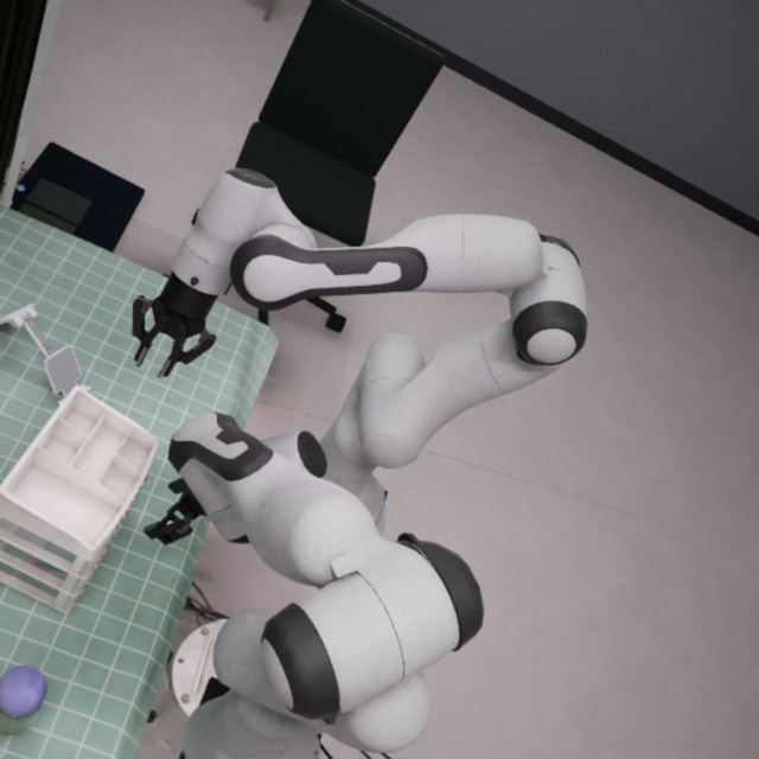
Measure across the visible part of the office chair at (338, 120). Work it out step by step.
Real span ≈ 41.3 cm
Opposite edges: (271, 88), (393, 146)
Span in the image = √((393 − 271)² + (146 − 88)²) = 135 px
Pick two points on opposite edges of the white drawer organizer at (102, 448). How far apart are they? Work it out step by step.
Real span ≈ 31.7 cm
Opposite edges: (12, 588), (117, 410)
Span in the image = √((117 − 12)² + (588 − 410)²) = 207 px
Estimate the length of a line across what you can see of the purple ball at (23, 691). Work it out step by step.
Real span ≈ 6.3 cm
Opposite edges: (23, 665), (23, 715)
Span in the image = 715 − 665 = 50 px
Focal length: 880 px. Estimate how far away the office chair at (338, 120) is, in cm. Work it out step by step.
Depth = focal length × real span / span in the image = 880 × 41.3 / 135 = 269.2 cm
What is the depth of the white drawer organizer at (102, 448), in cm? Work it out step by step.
Depth = focal length × real span / span in the image = 880 × 31.7 / 207 = 134.8 cm
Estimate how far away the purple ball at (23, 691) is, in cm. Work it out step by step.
Depth = focal length × real span / span in the image = 880 × 6.3 / 50 = 110.9 cm
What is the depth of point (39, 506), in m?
1.244
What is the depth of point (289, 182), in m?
2.655
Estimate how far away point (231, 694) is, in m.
1.220
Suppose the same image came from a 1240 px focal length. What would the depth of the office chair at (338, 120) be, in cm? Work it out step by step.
Depth = focal length × real span / span in the image = 1240 × 41.3 / 135 = 379.3 cm
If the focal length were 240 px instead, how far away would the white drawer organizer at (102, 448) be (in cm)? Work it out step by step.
Depth = focal length × real span / span in the image = 240 × 31.7 / 207 = 36.8 cm
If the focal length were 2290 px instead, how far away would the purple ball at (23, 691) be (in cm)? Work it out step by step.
Depth = focal length × real span / span in the image = 2290 × 6.3 / 50 = 288.5 cm
